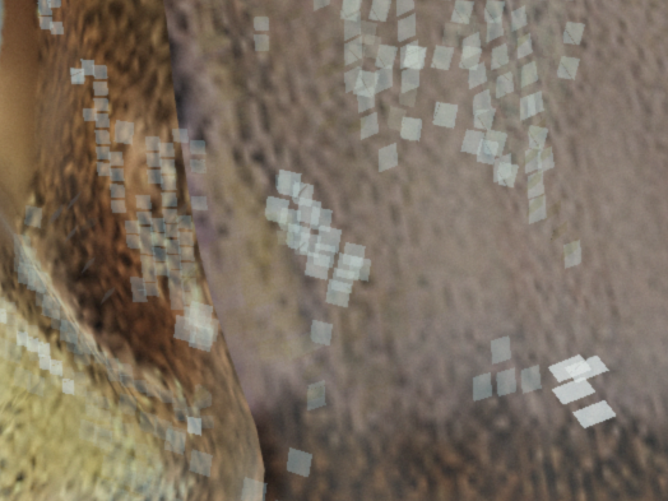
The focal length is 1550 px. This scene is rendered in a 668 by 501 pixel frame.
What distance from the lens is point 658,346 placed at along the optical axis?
0.210ft

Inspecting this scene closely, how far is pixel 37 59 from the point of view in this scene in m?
0.065

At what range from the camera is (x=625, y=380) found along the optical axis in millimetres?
63

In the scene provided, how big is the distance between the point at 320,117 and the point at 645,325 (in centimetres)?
1.6

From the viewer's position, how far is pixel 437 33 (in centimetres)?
6.3

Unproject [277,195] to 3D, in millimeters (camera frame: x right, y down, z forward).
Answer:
(-2, -2, 56)

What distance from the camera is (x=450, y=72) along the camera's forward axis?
6.2cm

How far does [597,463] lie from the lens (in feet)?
0.197

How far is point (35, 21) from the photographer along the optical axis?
65 millimetres

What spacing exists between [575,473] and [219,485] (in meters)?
0.013

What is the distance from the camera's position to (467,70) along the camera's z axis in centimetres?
6.3

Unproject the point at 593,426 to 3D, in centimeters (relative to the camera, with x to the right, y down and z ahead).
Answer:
(1.0, 0.7, 6.1)

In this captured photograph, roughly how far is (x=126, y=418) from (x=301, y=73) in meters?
0.016

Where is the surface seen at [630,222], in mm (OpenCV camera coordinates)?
(12, -1, 66)

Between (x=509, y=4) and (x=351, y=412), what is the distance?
0.066 feet

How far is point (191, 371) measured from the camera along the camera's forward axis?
57 mm
